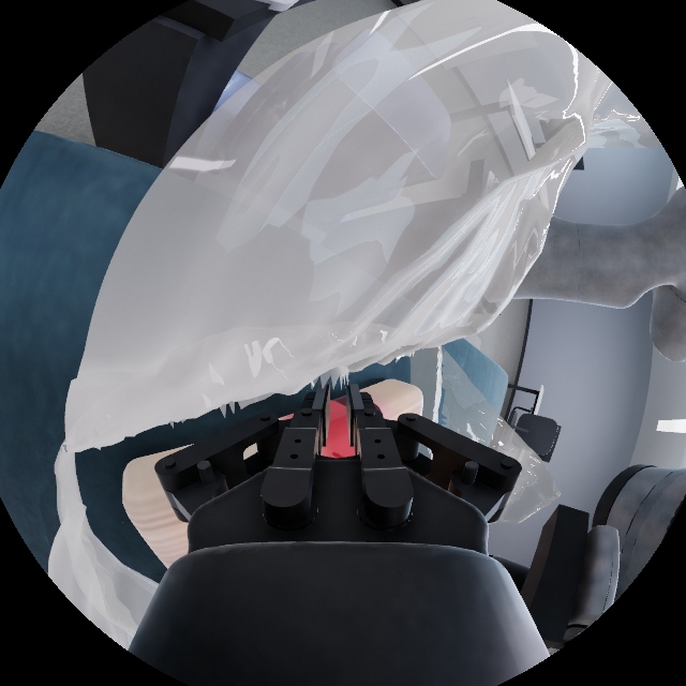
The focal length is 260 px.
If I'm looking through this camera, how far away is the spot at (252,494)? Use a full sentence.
The picture puts the spot at (252,494) at a depth of 0.063 metres.
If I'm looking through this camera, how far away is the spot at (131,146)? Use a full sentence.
The picture puts the spot at (131,146) at a depth of 0.188 metres.
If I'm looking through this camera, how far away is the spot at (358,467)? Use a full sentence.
The picture puts the spot at (358,467) at a depth of 0.078 metres.
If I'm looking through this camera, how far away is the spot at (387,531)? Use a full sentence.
The picture puts the spot at (387,531) at a depth of 0.051 metres.
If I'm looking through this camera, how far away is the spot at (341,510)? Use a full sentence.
The picture puts the spot at (341,510) at a depth of 0.059 metres.
